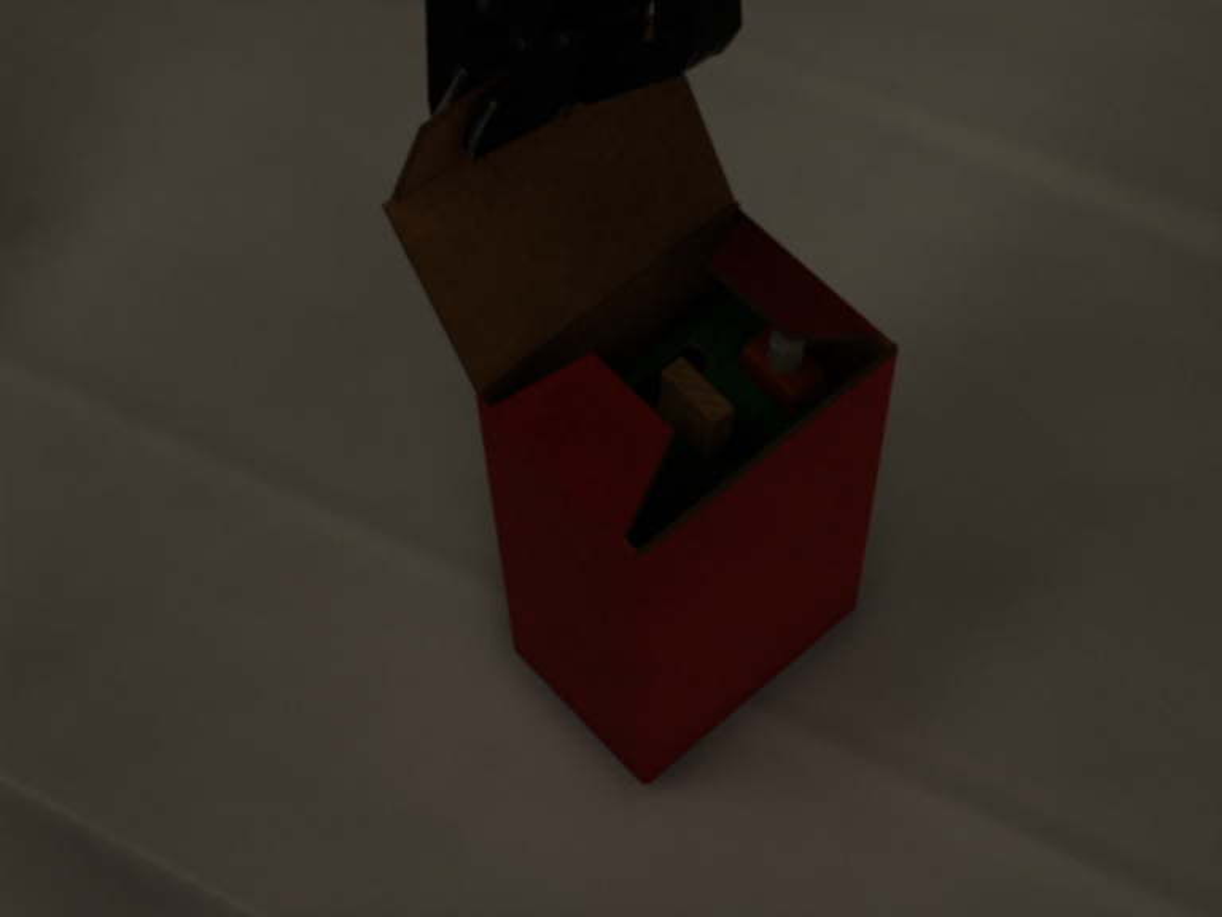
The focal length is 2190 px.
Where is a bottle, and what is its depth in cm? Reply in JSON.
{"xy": [769, 370], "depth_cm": 63.2}
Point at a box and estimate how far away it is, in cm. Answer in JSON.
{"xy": [673, 629], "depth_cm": 63.1}
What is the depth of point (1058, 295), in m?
0.808
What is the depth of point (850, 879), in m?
0.700
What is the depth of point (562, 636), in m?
0.681
